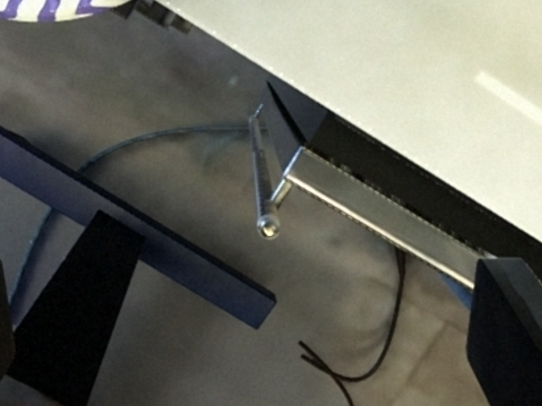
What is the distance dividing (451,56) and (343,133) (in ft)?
0.261

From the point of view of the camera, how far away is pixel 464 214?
381 mm

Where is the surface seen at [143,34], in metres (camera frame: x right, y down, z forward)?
(-0.214, -0.282, 1.126)

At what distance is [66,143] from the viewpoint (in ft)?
3.812

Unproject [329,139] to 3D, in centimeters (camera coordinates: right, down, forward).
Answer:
(3.1, -3.5, 36.7)

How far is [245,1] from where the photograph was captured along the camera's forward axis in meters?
0.294

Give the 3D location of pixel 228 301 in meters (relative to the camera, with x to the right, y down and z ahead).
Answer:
(-0.071, 0.163, 1.147)

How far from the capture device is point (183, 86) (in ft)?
3.776

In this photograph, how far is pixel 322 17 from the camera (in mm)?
298

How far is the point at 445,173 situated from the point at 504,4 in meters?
0.080

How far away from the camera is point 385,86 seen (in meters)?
0.307

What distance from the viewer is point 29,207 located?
1185 mm

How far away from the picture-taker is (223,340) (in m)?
1.268

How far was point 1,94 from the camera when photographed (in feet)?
3.725
